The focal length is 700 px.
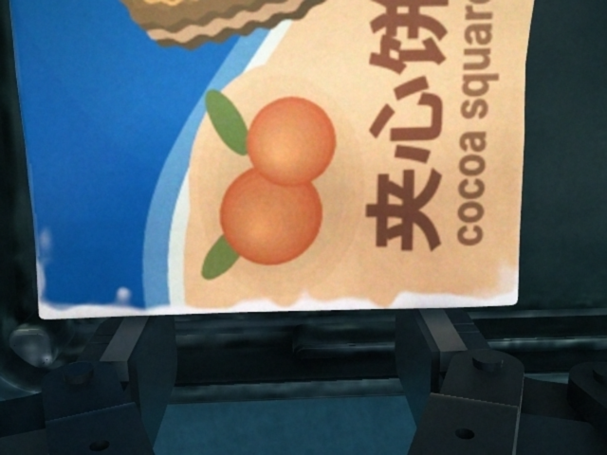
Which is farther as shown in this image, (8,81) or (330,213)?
(8,81)

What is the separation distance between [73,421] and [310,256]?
0.058m

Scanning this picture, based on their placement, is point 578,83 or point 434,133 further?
point 578,83

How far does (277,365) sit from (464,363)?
0.081 metres

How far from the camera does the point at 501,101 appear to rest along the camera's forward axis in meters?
0.132

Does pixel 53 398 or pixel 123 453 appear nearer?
pixel 123 453

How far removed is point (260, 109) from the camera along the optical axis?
0.429 ft

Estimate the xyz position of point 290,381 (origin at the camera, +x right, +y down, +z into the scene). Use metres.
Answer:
(-0.003, 0.039, 0.178)

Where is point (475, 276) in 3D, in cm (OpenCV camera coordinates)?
(3.4, 1.0, 13.8)

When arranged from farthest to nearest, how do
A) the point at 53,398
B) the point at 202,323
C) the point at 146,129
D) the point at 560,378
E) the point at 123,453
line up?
the point at 202,323, the point at 560,378, the point at 146,129, the point at 53,398, the point at 123,453

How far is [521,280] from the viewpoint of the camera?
0.210 meters

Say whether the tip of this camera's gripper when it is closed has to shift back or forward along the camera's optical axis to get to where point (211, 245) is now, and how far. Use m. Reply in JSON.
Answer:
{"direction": "back", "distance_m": 0.023}

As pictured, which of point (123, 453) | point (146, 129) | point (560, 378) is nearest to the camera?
point (123, 453)

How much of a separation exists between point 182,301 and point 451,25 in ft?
0.243

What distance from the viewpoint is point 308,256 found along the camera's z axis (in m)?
0.138

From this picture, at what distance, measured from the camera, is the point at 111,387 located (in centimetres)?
11.2

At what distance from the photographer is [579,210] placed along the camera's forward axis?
20.6cm

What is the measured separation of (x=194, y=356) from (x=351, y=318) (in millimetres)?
48

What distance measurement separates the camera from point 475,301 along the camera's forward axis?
5.49 inches

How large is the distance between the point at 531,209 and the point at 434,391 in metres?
0.096

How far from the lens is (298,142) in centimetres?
13.2

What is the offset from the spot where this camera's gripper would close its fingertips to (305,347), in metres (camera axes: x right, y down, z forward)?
(0.005, 0.009, 0.034)

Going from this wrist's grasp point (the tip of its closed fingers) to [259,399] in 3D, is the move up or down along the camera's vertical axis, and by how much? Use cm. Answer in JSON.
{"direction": "down", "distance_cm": 2.0}

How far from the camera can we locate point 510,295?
14.0 centimetres

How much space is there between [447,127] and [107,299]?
74 millimetres

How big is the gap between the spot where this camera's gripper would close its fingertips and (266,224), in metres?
0.035

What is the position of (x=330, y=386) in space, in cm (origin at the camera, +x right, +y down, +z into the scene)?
(0.7, 4.1, 17.8)
